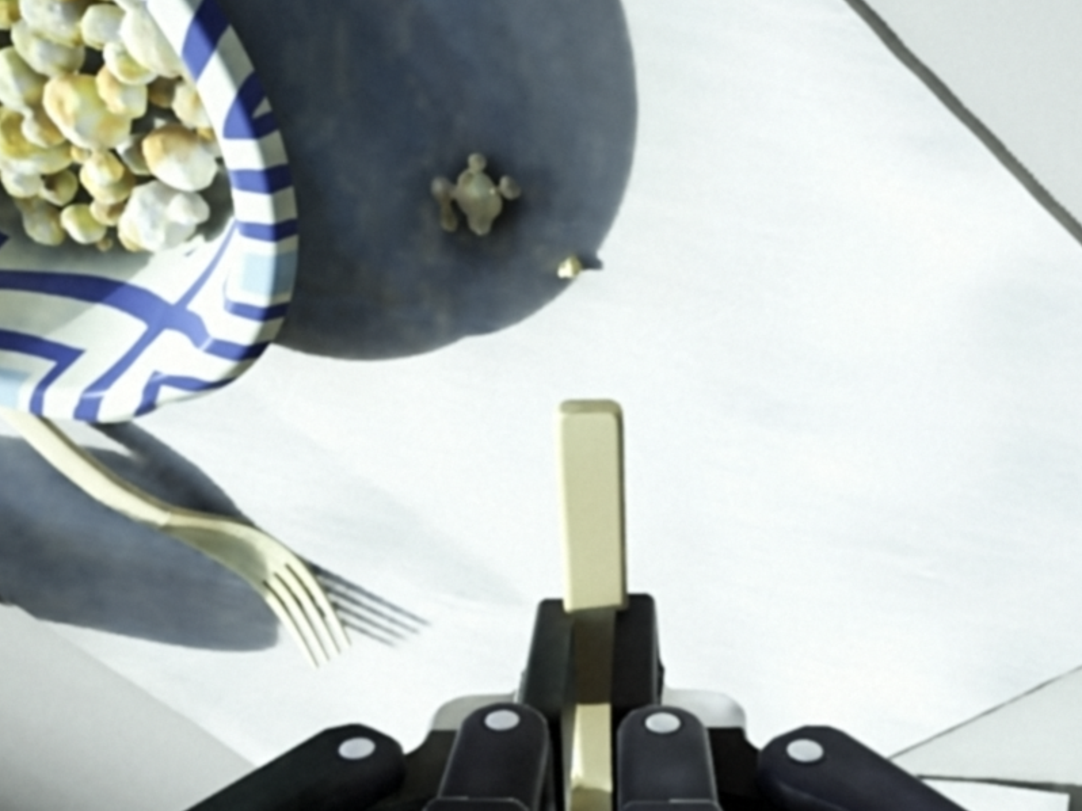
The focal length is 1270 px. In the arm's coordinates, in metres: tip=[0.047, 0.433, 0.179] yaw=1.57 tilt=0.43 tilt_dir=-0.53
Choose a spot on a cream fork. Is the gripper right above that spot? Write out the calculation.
Cream fork: at (271, 556)
Spot straight below the gripper: (708, 325)
Gap right in the picture ≈ -0.126 m
Gap up in the picture ≈ -0.102 m
Picture right, in the arm's axes = (cos(yaw), sin(yaw)) = (cos(1.57), sin(1.57)) = (0.001, 1.000)
Picture up, in the arm's axes = (-sin(yaw), cos(yaw)) = (-1.000, 0.001)
Move = gap right × picture right + gap up × picture up = -0.126 × (0.001, 1.000) + (-0.102) × (-1.000, 0.001) = (0.102, -0.126) m
Target = tip + move = (0.047, 0.433) + (0.102, -0.126) = (0.149, 0.307) m
Length of the move = √(0.102² + (-0.126)²) = 0.162 m
Lined up (within 0.02 m)? 0.162 ≥ 0.02, so no
